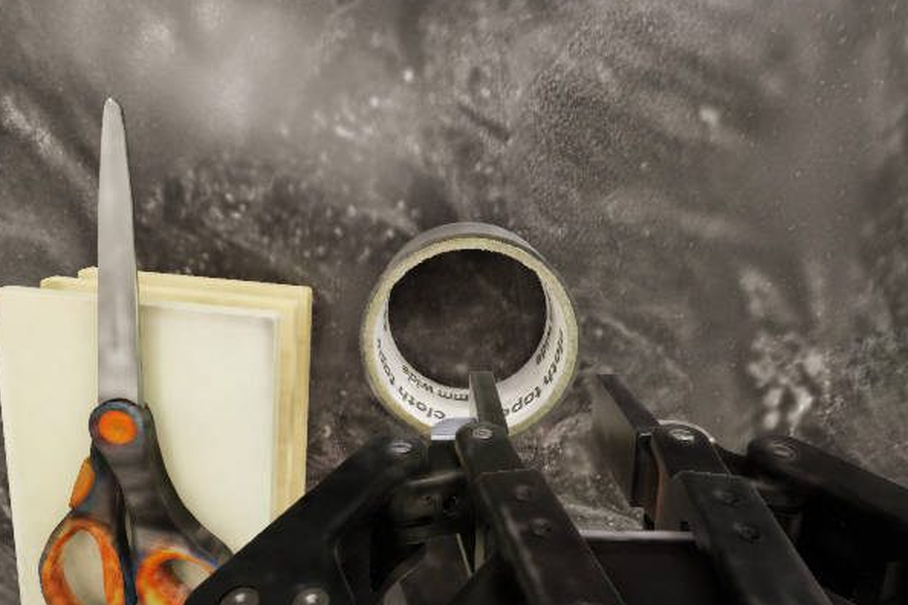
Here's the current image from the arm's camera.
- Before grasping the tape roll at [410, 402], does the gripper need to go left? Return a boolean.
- True
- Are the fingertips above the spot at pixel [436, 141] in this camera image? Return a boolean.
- False
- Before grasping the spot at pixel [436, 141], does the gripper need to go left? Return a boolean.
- True
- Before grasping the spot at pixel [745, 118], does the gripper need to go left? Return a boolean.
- False
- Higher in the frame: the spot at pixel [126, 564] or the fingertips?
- The fingertips
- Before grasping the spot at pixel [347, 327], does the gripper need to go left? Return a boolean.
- True
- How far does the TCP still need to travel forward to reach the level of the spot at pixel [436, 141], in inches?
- 3.7in
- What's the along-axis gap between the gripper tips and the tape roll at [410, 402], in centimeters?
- 5.1cm
